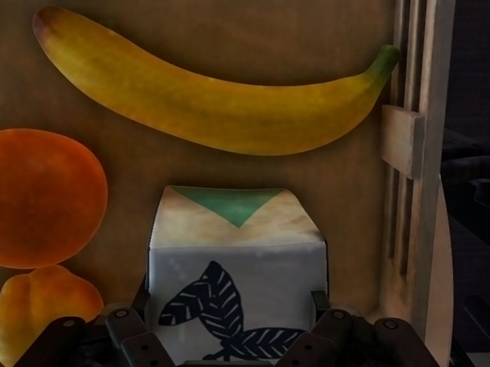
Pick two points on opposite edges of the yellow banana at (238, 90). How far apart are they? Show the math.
True size ~ 15.8 cm
Opposite edges: (58, 69), (373, 106)
Apparent size = sqrt((373 - 58)**2 + (106 - 69)**2) = 317 px
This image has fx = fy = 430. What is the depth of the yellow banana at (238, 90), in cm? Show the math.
Depth = focal length * true size / apparent size = 430 * 15.8 / 317 = 21.4 cm
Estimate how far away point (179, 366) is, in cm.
14.4
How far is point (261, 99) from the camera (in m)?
0.212
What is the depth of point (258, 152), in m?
0.223
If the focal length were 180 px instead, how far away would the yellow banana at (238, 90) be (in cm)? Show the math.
Depth = focal length * true size / apparent size = 180 * 15.8 / 317 = 9.0 cm
